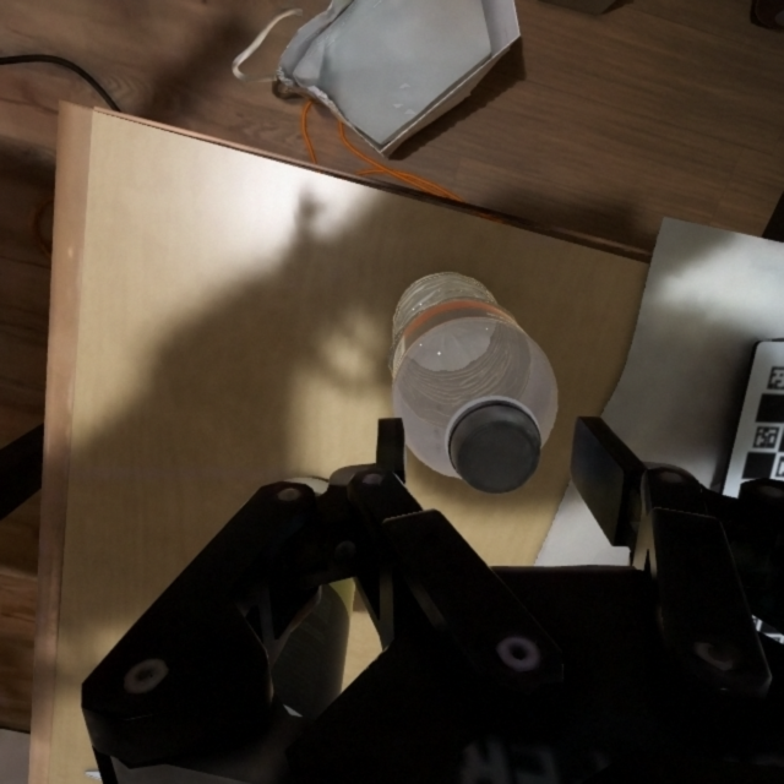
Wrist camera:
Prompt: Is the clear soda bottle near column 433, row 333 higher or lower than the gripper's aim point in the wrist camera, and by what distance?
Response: About 2.6 cm up.

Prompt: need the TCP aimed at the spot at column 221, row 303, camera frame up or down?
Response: It has to go up to point at the spot at column 221, row 303.

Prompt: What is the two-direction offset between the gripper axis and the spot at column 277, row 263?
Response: Slide 10.4 cm left and 3.7 cm up.

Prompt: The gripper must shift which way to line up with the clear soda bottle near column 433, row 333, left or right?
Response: For the clear soda bottle near column 433, row 333, it's left.

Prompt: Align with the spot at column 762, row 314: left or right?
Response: right

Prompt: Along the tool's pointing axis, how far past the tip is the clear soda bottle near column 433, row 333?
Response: About 4.3 cm along the axis.

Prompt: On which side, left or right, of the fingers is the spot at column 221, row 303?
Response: Should be left.

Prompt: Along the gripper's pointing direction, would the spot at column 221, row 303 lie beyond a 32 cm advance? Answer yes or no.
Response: no

